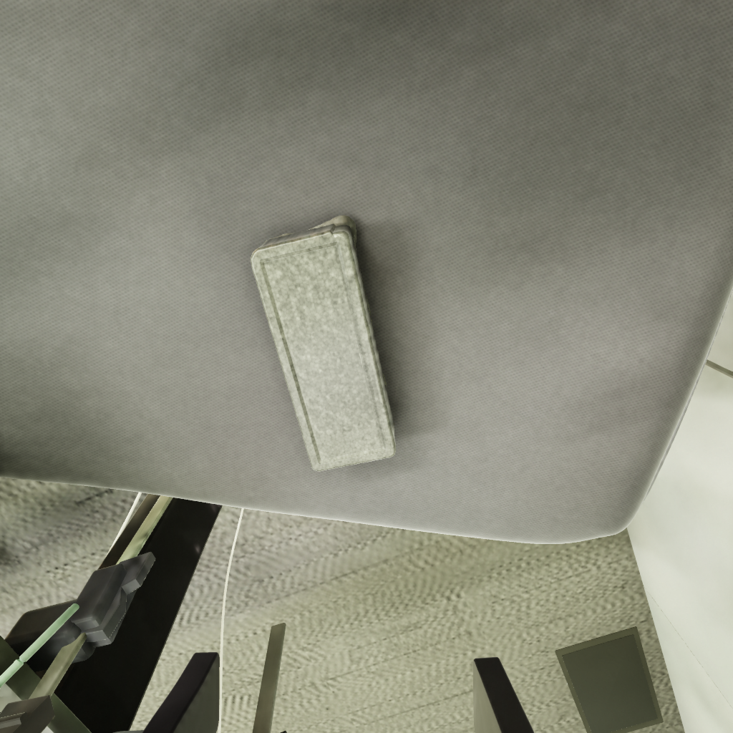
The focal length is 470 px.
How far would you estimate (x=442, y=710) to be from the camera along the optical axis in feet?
4.899

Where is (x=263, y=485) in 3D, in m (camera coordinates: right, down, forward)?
(-0.068, 0.078, 0.312)

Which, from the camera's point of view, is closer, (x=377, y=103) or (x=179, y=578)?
(x=377, y=103)

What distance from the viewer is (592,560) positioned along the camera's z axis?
1.295 m

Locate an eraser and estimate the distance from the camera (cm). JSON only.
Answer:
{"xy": [295, 296], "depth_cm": 23.3}

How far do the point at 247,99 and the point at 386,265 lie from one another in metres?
0.105

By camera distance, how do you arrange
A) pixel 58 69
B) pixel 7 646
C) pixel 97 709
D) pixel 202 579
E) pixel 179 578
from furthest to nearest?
pixel 202 579 → pixel 179 578 → pixel 97 709 → pixel 7 646 → pixel 58 69

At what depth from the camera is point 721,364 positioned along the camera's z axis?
0.563 m

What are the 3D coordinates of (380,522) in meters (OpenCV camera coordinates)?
(0.010, 0.110, 0.333)

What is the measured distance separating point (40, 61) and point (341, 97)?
0.139m

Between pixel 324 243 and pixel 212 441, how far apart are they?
0.487 ft

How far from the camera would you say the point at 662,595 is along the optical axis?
1188 mm

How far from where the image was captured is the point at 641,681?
1462 millimetres

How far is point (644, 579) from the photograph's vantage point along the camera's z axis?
129.2 cm

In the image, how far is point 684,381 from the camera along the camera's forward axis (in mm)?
270

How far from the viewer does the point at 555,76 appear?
22.4 cm

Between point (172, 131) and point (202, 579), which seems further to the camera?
point (202, 579)

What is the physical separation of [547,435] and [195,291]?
22.1 centimetres
